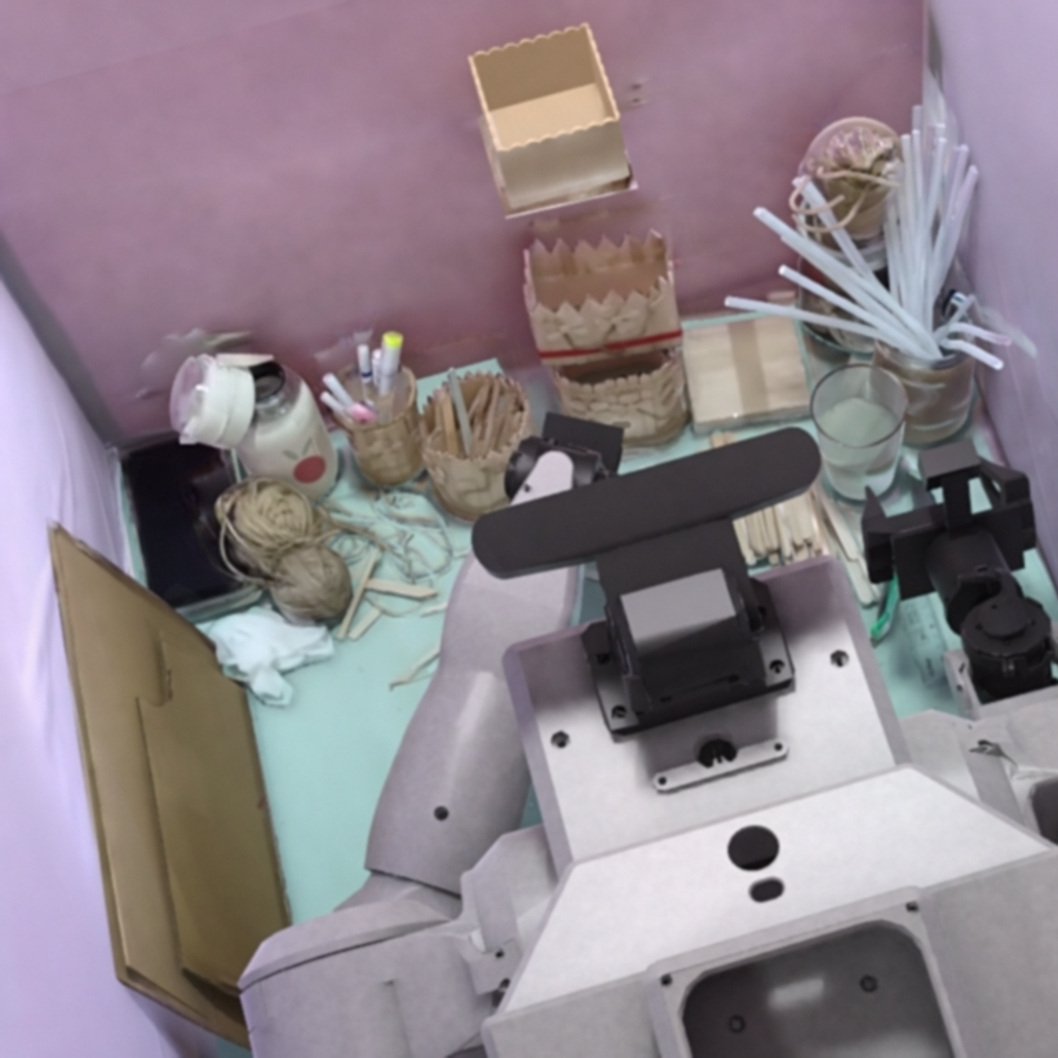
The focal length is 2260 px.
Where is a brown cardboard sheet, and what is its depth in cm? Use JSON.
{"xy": [219, 922], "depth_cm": 172.6}
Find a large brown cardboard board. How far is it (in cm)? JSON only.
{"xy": [130, 657], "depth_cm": 177.2}
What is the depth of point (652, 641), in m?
1.079
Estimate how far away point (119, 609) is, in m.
1.786
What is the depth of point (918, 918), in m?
0.940
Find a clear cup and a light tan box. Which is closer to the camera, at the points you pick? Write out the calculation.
Clear cup: at (857, 437), depth ≈ 194.4 cm
Light tan box: at (568, 134), depth ≈ 169.3 cm
Compare the depths: 169.3 < 194.4
Closer: light tan box
